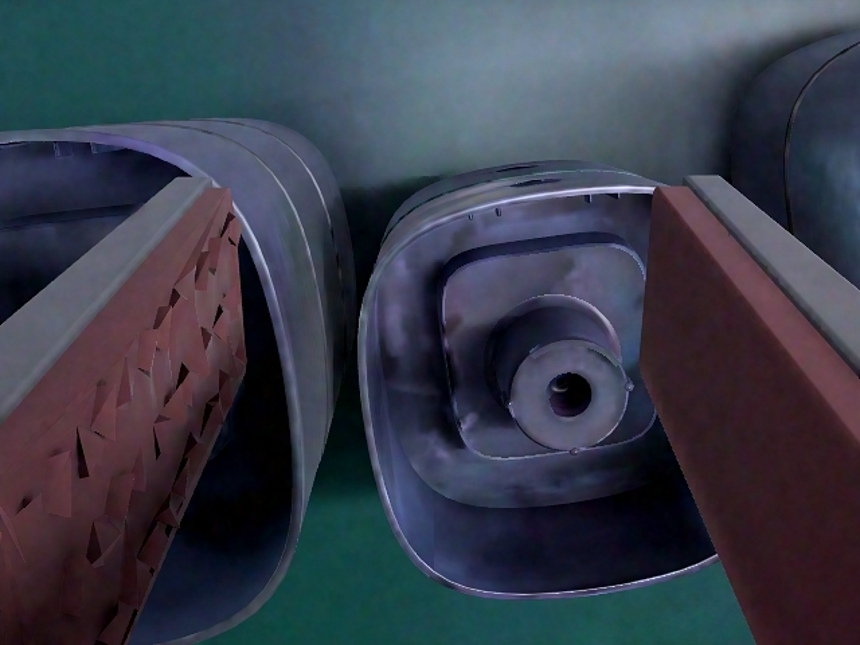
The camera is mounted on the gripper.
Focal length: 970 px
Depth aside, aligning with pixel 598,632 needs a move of two inches right and seven inches down.
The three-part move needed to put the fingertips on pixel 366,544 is one inch left, five inches down and six inches forward.
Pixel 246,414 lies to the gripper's left.
